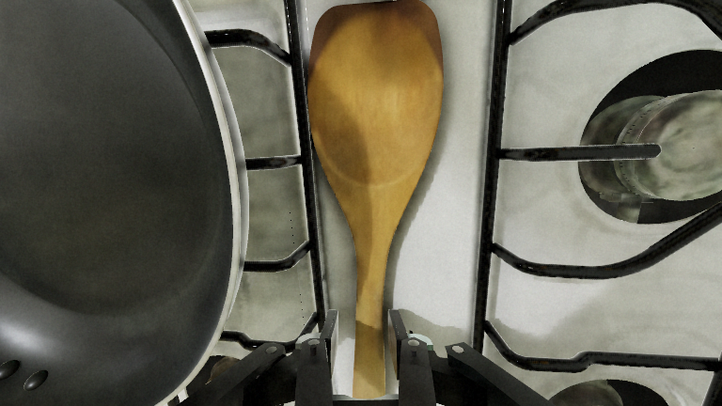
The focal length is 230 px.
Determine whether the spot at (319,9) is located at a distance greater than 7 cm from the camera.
yes

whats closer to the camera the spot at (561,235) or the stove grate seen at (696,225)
stove grate seen at (696,225)

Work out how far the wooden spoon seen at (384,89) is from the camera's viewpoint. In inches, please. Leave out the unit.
4.9

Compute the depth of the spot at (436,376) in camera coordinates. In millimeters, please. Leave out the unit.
100

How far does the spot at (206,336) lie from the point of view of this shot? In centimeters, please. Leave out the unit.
10.9

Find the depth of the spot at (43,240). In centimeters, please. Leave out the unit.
14.0

